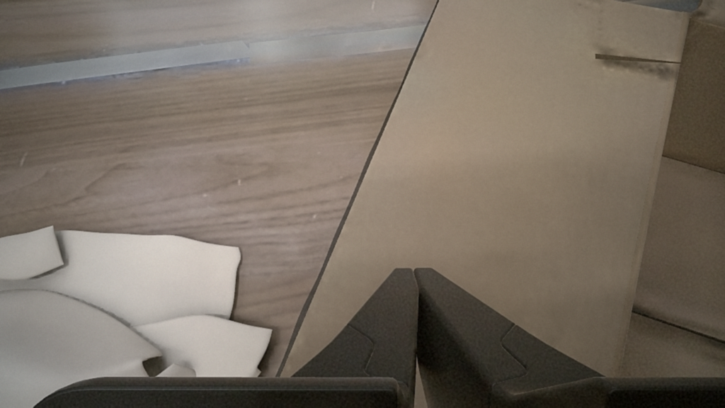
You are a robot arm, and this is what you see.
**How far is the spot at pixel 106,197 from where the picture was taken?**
roughly 29.6 cm

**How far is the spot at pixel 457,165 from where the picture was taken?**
roughly 17.4 cm

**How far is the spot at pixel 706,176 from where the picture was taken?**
roughly 27.6 cm

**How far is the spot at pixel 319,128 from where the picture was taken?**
roughly 30.7 cm

